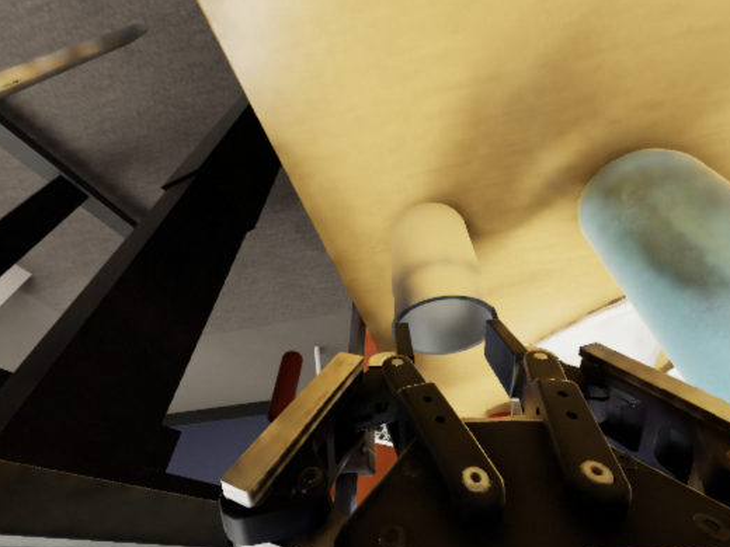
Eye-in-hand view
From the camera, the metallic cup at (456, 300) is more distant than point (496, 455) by 0.130m.
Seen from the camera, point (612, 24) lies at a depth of 0.138m.
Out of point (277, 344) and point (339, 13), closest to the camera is point (339, 13).
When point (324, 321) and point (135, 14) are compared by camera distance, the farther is point (324, 321).
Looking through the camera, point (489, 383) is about 0.414m away.
